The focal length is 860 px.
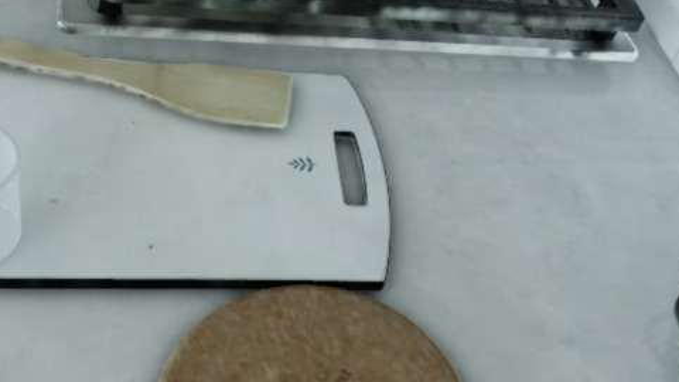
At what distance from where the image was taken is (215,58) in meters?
0.707

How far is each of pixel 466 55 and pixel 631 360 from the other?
1.075ft

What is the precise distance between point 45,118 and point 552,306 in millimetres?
375

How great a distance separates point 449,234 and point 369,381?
149mm

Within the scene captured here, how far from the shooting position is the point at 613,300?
594mm

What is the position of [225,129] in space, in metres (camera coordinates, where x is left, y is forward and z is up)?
(0.083, 0.637, 0.045)

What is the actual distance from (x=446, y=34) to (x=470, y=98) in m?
0.080

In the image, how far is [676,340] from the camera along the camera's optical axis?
1.897ft

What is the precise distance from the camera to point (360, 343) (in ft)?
1.716

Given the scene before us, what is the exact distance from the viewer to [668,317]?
1.941 ft

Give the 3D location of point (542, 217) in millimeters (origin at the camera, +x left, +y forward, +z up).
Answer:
(-155, 642, -20)

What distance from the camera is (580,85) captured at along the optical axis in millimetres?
772

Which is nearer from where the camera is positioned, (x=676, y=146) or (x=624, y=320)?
(x=624, y=320)

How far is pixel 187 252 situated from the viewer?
0.552 m

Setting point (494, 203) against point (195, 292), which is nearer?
point (195, 292)

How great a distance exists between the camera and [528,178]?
670 millimetres

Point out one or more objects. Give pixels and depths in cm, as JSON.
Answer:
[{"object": "wooden spatula", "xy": [258, 91], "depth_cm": 66.1}, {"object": "white cutting board", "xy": [108, 198], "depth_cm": 57.2}]

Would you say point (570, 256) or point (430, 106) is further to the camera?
point (430, 106)
